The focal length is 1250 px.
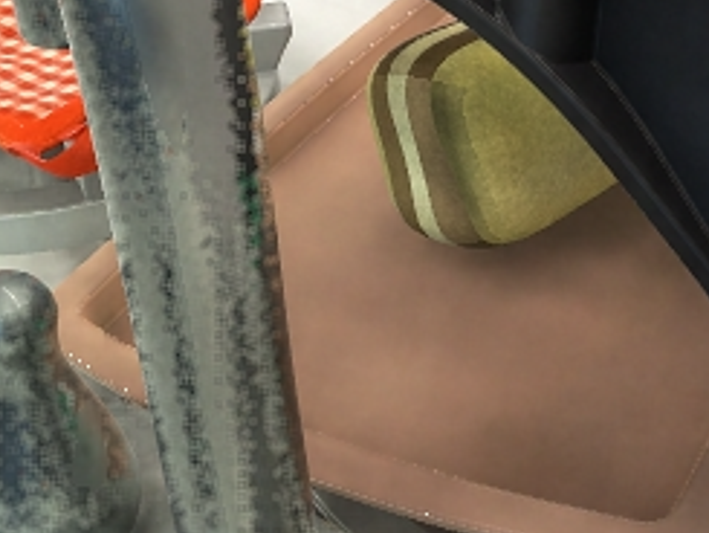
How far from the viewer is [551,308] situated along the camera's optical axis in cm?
27.4

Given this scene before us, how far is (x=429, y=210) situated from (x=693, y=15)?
0.392 ft

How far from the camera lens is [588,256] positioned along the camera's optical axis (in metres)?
0.288

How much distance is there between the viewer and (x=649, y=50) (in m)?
0.168

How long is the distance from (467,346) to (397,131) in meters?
0.048

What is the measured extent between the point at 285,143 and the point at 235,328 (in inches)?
7.63

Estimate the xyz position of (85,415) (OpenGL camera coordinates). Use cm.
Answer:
(-4.3, -2.4, -20.0)

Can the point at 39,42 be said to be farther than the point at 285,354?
Yes

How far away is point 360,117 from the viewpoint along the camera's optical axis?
0.346m

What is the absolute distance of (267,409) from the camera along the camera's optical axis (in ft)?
0.492

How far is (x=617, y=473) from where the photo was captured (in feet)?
0.773

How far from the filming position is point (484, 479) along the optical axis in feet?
0.776

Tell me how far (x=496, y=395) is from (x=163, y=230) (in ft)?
0.447

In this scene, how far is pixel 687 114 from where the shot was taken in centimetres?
16.7

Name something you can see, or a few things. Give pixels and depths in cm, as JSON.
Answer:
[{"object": "tap spout", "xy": [209, 322], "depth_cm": 13.8}, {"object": "toy tap", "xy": [88, 473], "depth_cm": 20.0}]

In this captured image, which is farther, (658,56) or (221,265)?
(658,56)

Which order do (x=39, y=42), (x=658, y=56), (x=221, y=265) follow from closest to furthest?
1. (x=221, y=265)
2. (x=658, y=56)
3. (x=39, y=42)

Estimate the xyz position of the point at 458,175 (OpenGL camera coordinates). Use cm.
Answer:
(2.2, 1.9, -26.7)
